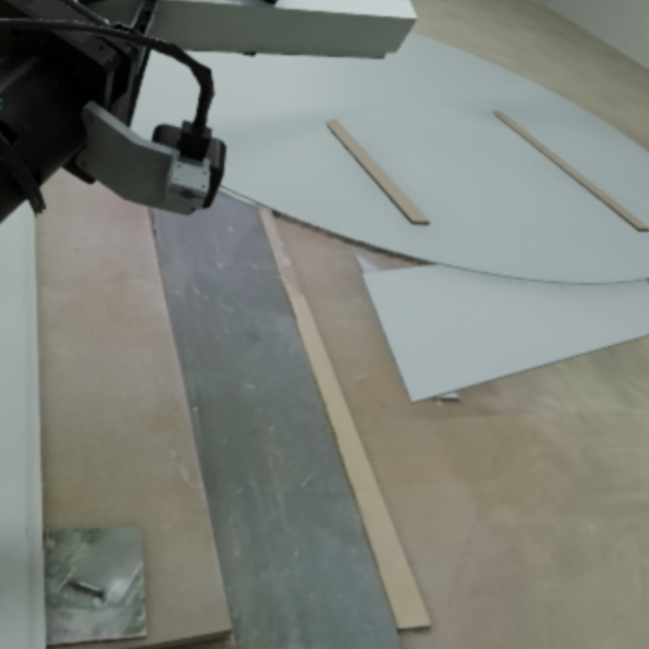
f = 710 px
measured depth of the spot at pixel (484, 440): 89.8 centimetres
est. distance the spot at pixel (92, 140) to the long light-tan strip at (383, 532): 49.3 centimetres
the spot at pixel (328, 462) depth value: 79.4 centimetres
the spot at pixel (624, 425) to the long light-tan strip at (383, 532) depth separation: 26.2 centimetres
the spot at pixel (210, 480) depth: 74.0 centimetres
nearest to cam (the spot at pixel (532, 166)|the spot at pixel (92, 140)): the spot at pixel (92, 140)
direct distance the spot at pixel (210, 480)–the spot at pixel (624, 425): 60.8 centimetres
